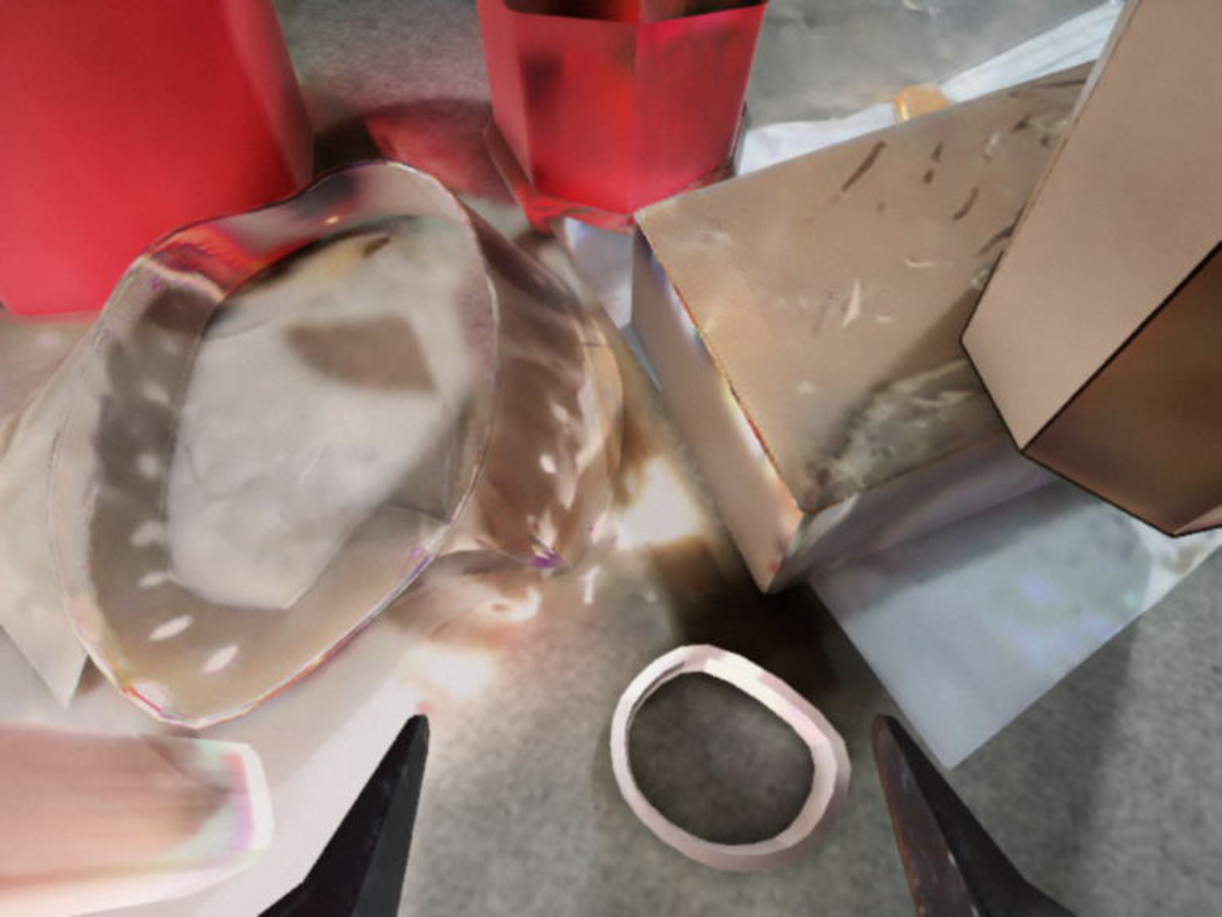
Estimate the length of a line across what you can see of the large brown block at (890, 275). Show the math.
True size ≈ 19.8 cm
Endpoints: (846, 140), (970, 514)
Size in the image = sqrt((970 - 846)^2 + (514 - 140)^2) = 394 px
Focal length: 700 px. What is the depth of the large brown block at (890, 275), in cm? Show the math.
Depth = focal length * true size / size in the image = 700 * 19.8 / 394 = 35.2 cm
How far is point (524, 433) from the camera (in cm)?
32.8
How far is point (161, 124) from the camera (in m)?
0.34
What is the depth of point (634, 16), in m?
0.31
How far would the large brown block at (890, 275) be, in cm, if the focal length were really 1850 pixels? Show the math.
Depth = focal length * true size / size in the image = 1850 * 19.8 / 394 = 93.0 cm
